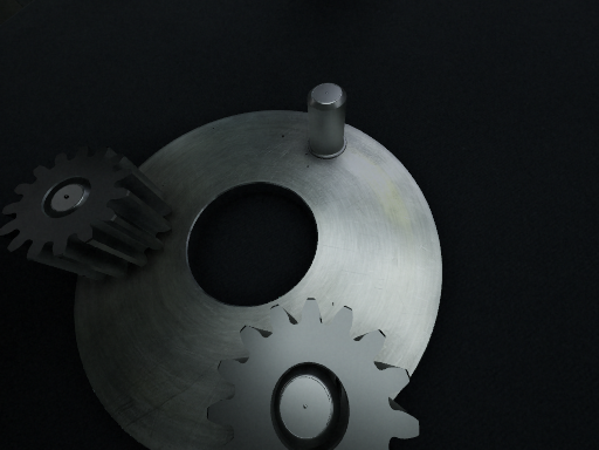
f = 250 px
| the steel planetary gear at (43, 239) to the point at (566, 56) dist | 24.1 cm. |
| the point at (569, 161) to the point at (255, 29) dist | 19.0 cm. |
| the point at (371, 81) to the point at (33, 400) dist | 19.9 cm. |
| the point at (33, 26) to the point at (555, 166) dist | 36.8 cm. |
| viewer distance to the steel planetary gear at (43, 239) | 7.5 cm. |
